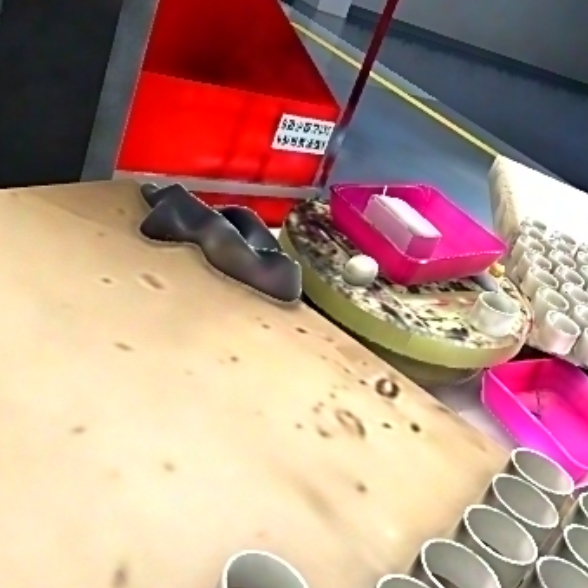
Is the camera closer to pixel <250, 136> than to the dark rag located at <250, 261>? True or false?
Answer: False.
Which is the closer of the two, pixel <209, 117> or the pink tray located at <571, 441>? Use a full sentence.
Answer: Depth-wise, of pixel <209, 117> and the pink tray located at <571, 441>, the nearer is the pink tray located at <571, 441>.
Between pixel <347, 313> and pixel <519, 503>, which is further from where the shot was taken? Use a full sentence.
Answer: Comparing pixel <519, 503> with pixel <347, 313>, the object at greater depth is pixel <347, 313>.
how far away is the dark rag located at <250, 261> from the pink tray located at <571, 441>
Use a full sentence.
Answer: In the real scene, the pink tray located at <571, 441> and the dark rag located at <250, 261> are separated by 25.3 cm, point to point.
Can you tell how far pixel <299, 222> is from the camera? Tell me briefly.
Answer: Pixel <299, 222> has a depth from the camera of 51.2 cm.
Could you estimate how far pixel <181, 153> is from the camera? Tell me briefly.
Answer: Pixel <181, 153> is at a depth of 213.1 cm.
